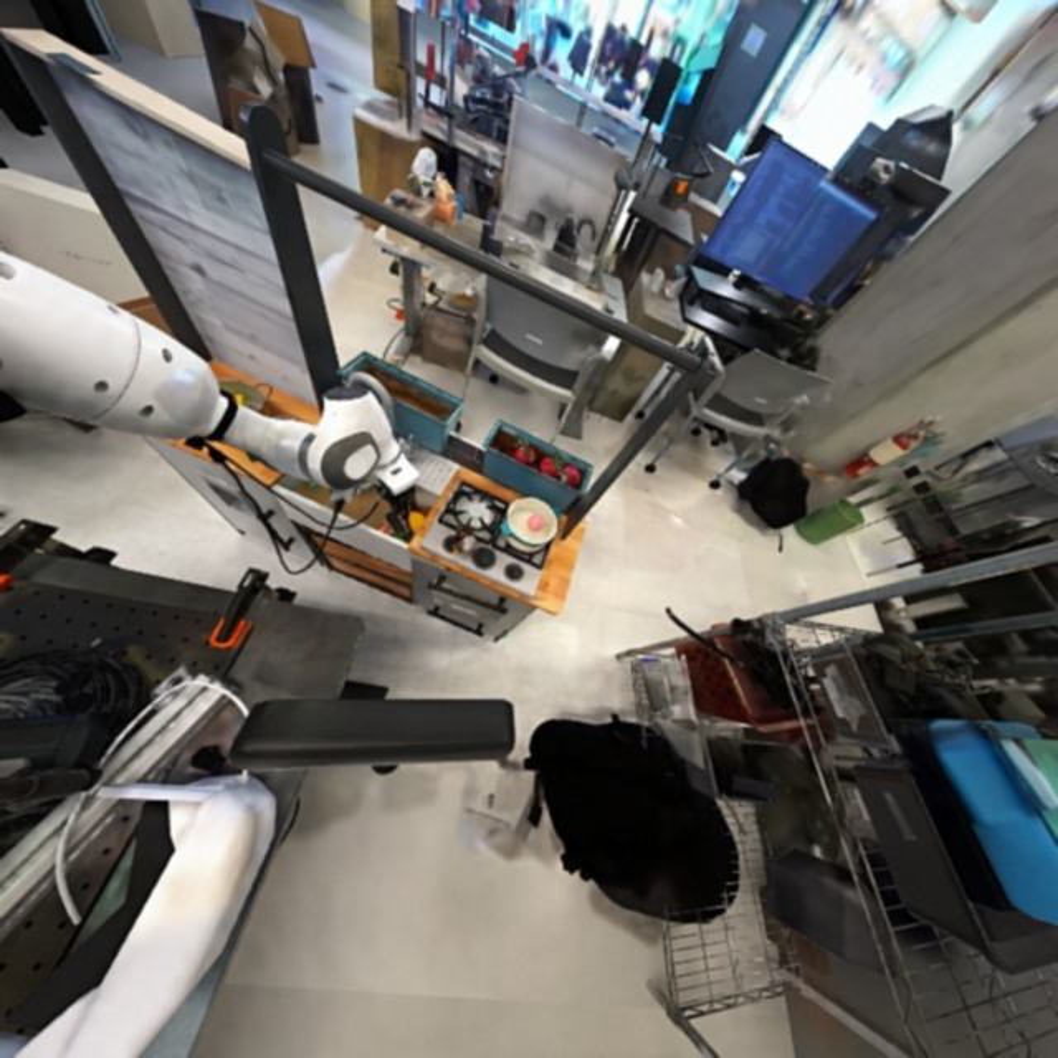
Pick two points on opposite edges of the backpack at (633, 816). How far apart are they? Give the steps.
Physical size ≈ 48.9 cm
Edges: (563, 870), (687, 776)
Size in pixels = √((687 - 563)² + (870 - 776)²) = 156 px
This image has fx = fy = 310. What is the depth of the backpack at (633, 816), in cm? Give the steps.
Distance from the camera = focal length · physical size / size in pixels = 310 · 48.9 / 156 = 97.2 cm
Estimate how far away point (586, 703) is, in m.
1.23
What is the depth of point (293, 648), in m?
0.46
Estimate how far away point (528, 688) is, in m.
1.19
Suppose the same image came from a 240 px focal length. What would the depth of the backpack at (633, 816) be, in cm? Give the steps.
Distance from the camera = focal length · physical size / size in pixels = 240 · 48.9 / 156 = 75.2 cm
